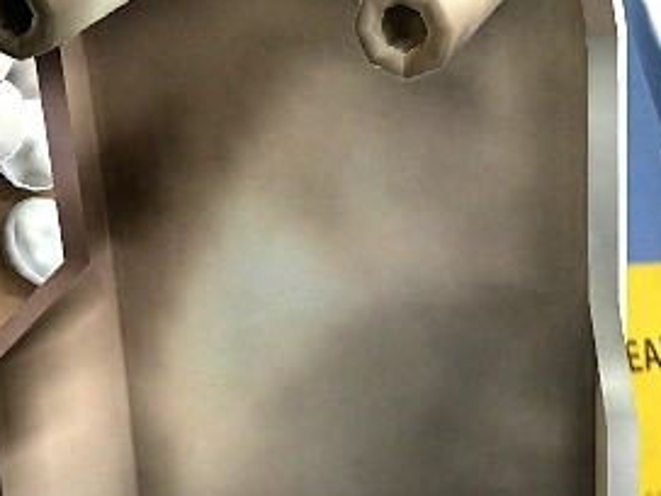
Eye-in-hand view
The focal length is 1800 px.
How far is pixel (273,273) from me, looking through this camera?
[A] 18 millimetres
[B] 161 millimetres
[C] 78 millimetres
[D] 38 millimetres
[C] 78 millimetres
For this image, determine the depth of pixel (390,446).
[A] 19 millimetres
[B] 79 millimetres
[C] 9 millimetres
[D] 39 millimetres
[B] 79 millimetres
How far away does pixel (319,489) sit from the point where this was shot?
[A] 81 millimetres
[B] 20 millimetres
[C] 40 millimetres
[A] 81 millimetres
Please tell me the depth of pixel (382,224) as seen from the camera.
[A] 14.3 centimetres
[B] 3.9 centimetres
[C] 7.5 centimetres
[C] 7.5 centimetres
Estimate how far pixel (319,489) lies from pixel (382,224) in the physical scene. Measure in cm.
1.3 centimetres.
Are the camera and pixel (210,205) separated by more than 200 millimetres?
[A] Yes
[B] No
[B] No
